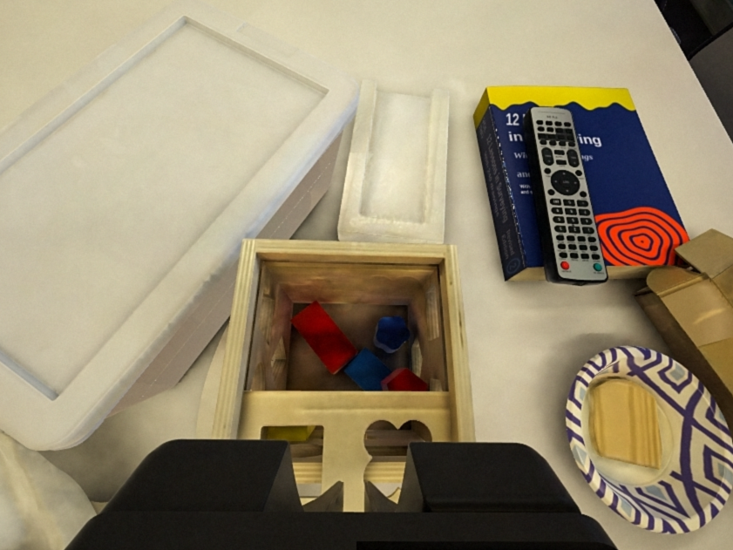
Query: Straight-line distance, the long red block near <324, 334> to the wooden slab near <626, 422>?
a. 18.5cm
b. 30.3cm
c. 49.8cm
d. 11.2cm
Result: b. 30.3cm
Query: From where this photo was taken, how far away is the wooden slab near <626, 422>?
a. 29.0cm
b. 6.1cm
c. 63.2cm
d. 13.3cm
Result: a. 29.0cm
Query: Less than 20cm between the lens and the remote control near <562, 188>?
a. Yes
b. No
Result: b. No
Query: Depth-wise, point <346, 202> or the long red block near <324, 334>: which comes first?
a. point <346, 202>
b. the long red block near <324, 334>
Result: b. the long red block near <324, 334>
